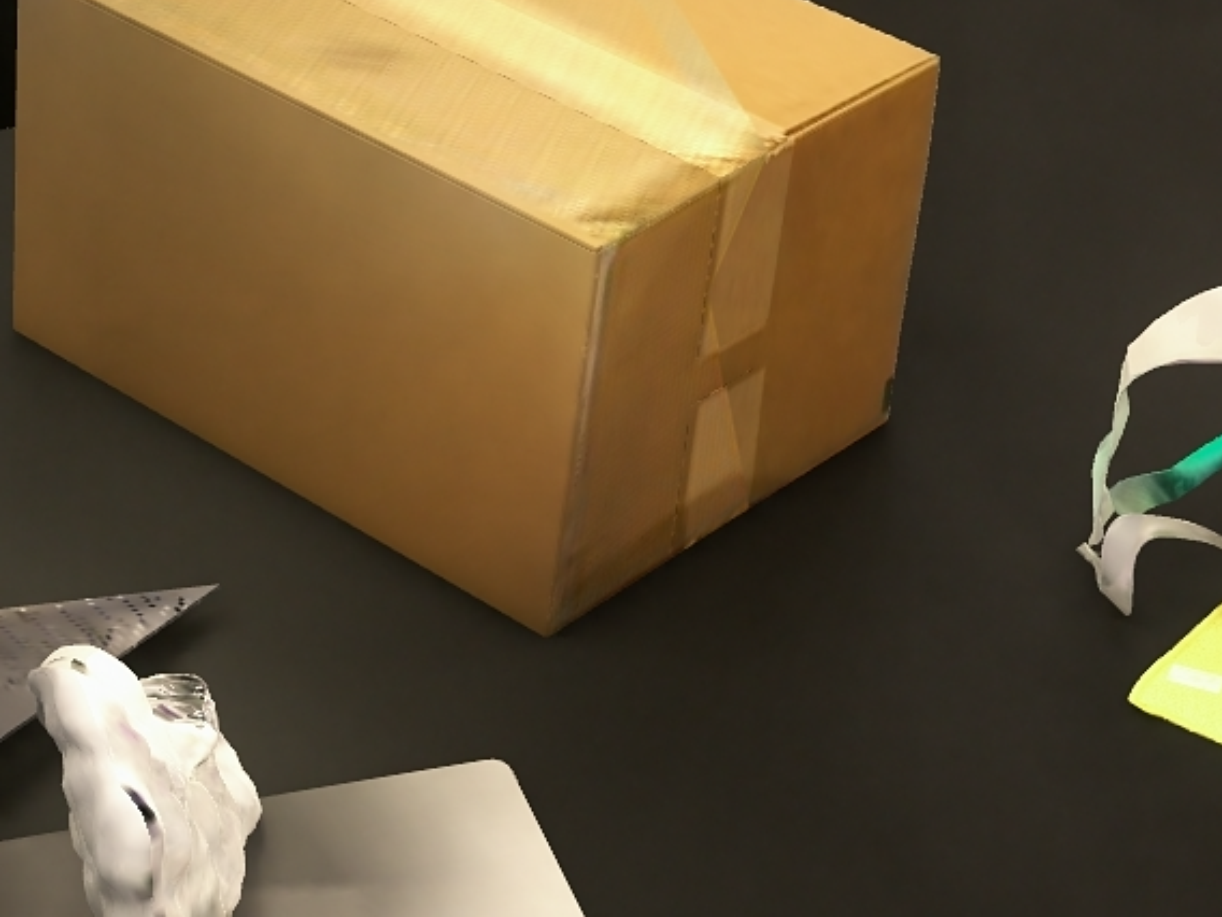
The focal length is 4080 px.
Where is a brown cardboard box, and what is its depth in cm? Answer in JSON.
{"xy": [416, 214], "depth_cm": 226.6}
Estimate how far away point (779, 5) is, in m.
2.46
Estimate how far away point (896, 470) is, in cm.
251.3
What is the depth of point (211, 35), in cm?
234.8
